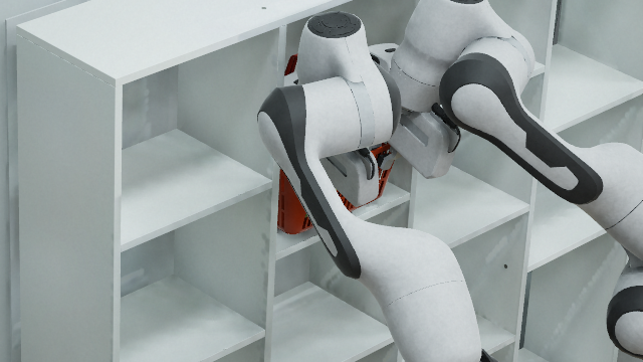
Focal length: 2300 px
1. please estimate depth for pixel (550,50)
A rough figure will do.
approx. 3.4 m
2. If you stretched a string from pixel (550,50) straight to pixel (278,353), how long would it be? A rough figure will do.
approx. 0.6 m
3. Estimate, in the real 3D scene, the distance from pixel (486,185) to pixel (145,156). A rough figure will do.
approx. 0.7 m
4. Estimate the distance between the camera and pixel (119,52). A rough figure will do.
approx. 2.8 m
5. So how far away from us is pixel (530,191) in this picture? A rough figure will do.
approx. 3.5 m
